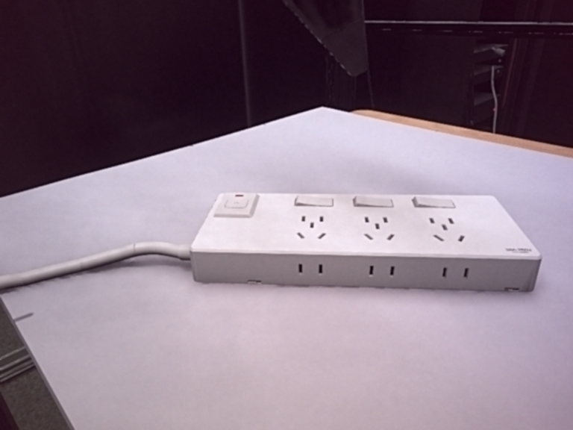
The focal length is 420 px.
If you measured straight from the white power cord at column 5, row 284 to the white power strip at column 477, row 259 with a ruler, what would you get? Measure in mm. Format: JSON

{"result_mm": 297}

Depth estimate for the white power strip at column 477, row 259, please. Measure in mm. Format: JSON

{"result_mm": 253}

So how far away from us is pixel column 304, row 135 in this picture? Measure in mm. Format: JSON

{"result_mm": 559}

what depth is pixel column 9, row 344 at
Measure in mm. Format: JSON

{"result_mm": 1159}

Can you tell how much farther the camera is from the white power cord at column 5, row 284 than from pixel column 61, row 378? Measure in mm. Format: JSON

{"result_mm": 61}

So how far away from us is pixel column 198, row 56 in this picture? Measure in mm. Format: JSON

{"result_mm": 1429}

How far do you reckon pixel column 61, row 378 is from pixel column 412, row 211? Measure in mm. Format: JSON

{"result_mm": 239}

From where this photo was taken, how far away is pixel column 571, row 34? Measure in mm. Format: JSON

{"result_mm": 1008}

